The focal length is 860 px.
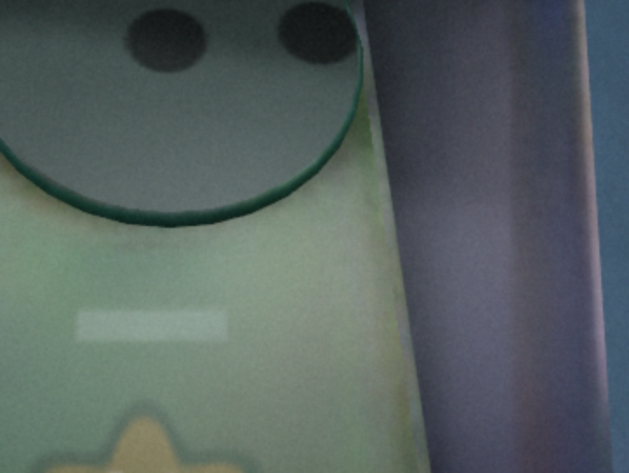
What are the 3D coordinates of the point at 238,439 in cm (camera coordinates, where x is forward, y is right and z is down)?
(11.3, -1.0, 2.7)

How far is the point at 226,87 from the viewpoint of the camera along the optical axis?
0.445 feet

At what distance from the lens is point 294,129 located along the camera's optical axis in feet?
0.44

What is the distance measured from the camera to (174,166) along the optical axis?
0.13 meters

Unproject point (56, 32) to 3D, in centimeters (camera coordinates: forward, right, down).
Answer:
(13.5, -4.2, -3.3)

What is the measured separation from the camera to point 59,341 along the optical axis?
0.376 feet

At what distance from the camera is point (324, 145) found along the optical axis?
13.4 cm

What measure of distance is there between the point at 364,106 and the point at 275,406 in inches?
2.06

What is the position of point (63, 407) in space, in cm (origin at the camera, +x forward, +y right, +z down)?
(11.1, -3.3, 2.3)

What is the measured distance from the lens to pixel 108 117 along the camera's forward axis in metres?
0.13

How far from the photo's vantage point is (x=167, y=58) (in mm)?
136

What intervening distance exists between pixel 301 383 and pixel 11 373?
40 millimetres

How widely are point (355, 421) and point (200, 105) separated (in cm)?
5.3

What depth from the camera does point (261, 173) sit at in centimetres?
13.0

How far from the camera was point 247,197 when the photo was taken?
0.418 feet
